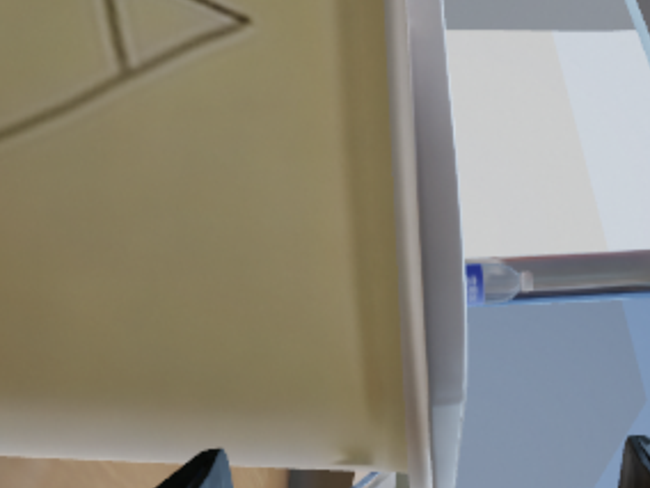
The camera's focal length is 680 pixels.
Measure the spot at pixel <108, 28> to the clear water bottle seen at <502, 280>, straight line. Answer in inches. ~33.2 inches
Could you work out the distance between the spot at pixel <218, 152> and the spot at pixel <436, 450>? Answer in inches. ~4.0 inches
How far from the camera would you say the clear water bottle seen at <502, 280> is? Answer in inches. ~38.2 inches
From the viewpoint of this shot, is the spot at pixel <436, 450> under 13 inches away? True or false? true
